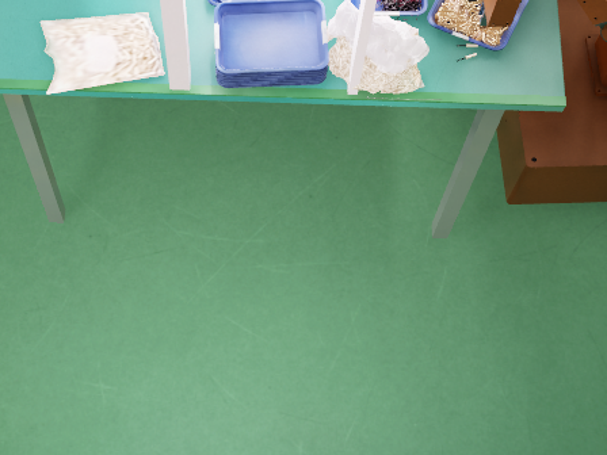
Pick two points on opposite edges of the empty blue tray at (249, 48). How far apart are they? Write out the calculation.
Real span ≈ 21.7 cm
Opposite edges: (215, 38), (326, 33)
Span in pixels = √((326 - 215)² + (38 - 33)²) = 111 px
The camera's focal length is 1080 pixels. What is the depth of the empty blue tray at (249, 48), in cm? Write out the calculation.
Distance = focal length × real span / span in pixels = 1080 × 21.7 / 111 = 211.1 cm
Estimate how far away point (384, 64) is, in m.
2.076
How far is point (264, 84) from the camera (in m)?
2.147
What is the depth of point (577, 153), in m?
2.625
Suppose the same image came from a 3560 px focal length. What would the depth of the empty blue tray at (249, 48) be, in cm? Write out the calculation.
Distance = focal length × real span / span in pixels = 3560 × 21.7 / 111 = 696.0 cm
